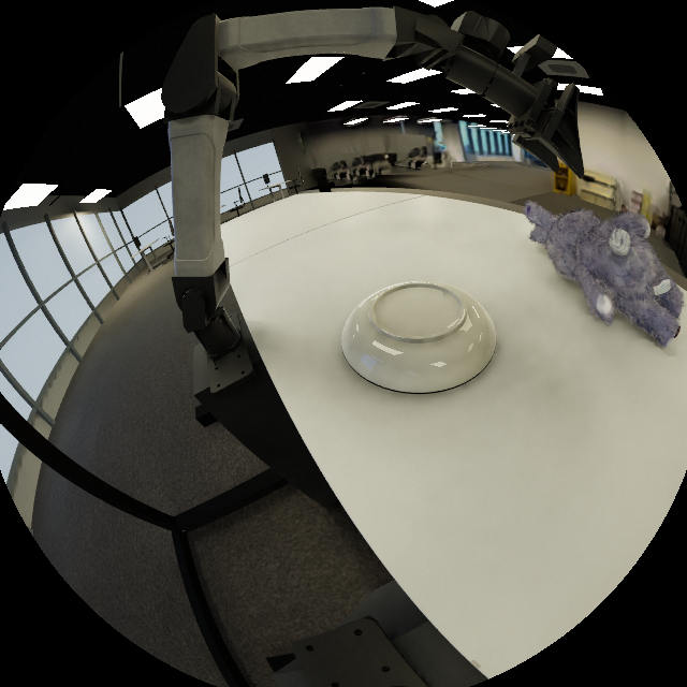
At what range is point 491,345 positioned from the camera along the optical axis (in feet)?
0.734

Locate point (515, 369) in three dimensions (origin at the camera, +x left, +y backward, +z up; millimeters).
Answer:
(-170, -208, -26)

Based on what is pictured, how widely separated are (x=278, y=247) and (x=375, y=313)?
0.509 m

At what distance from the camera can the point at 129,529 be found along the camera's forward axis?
71.6 cm

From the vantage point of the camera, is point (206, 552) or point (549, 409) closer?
point (549, 409)

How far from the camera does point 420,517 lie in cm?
14.0

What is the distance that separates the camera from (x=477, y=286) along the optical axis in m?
0.323

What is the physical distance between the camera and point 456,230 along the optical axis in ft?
1.652

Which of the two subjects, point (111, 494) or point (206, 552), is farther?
point (206, 552)

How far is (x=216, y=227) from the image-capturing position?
0.853 ft

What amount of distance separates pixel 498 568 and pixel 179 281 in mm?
422

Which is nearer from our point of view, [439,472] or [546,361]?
[439,472]

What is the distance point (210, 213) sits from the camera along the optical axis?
23.8cm

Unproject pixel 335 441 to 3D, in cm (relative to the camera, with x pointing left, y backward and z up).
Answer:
(0.7, -20.2, -8.3)

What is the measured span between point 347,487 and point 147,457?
1.583 m

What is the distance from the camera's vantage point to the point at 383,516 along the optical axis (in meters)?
0.147

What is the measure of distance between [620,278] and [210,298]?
0.521 meters
